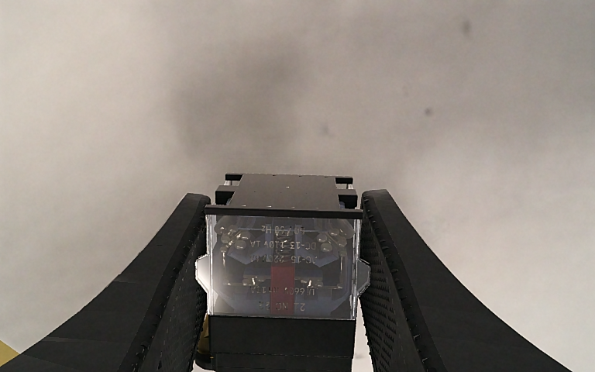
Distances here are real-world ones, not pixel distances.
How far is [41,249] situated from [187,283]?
104 millimetres

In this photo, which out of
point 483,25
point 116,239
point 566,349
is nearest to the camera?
point 483,25

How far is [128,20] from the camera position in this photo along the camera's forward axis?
0.140m

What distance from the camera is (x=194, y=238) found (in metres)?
0.099

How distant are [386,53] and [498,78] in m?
0.034

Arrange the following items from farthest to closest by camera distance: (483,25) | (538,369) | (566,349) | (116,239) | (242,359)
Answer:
(566,349) → (116,239) → (483,25) → (242,359) → (538,369)

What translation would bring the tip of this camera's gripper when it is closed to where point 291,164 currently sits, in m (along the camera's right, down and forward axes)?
(0.001, -0.015, 0.039)

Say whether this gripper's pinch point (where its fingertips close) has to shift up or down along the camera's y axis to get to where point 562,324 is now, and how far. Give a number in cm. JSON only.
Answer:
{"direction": "down", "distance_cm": 4.4}

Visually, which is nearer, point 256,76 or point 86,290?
point 256,76

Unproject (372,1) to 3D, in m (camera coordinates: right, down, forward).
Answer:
(0.021, -0.051, 0.138)

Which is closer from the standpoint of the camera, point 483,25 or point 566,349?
point 483,25

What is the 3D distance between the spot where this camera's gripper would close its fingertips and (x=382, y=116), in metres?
0.051

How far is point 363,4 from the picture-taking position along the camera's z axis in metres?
0.138

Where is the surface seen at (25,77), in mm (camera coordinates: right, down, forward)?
(-80, -32, 148)

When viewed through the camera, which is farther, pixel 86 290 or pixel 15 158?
pixel 86 290

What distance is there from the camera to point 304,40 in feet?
0.467

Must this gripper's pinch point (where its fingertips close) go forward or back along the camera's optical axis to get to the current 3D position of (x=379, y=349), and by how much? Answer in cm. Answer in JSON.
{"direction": "back", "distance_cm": 2.2}

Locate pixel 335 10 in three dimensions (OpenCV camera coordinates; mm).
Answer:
(10, -49, 139)

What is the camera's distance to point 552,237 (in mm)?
171

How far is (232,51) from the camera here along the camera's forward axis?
0.472 ft

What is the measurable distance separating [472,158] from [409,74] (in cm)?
3.5

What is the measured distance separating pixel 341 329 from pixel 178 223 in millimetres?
40

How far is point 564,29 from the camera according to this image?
0.141m

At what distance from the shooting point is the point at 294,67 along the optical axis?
0.146m

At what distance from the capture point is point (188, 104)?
0.151 metres

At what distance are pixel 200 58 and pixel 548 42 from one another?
9.9 cm
